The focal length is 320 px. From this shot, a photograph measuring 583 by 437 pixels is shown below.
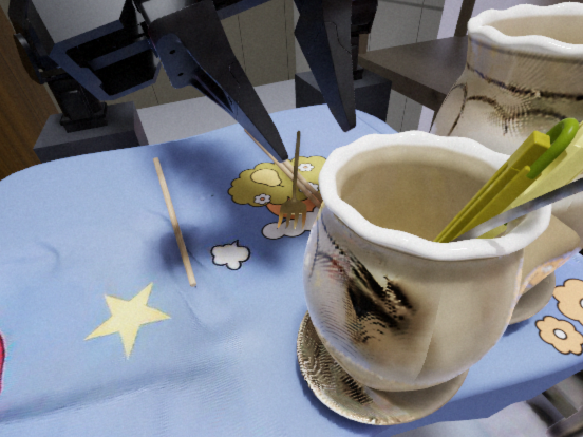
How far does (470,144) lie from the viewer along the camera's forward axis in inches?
5.25

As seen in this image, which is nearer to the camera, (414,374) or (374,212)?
(414,374)

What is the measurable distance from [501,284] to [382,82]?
1.908ft

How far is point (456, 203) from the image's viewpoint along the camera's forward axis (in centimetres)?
15.1

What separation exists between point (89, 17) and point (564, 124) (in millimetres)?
159

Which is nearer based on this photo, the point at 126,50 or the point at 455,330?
the point at 455,330

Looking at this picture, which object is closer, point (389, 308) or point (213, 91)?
point (389, 308)

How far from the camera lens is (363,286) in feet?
0.357

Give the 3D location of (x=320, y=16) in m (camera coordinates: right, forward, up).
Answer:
(0.014, 0.160, 0.097)

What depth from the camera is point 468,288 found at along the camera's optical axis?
0.325 ft

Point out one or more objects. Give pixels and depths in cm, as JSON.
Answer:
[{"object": "gold fork", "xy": [289, 210], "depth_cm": 30.5}, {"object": "single wooden stick", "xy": [180, 235], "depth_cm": 27.7}]

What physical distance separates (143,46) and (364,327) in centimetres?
16.3

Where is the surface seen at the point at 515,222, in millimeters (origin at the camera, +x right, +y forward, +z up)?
(72, 105, -1)

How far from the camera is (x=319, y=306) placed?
5.11 inches

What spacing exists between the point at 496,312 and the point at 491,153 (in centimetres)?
6.1

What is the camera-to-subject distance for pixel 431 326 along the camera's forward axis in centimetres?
10.5

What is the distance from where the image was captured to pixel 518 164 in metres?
0.086

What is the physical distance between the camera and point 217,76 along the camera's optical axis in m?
0.150
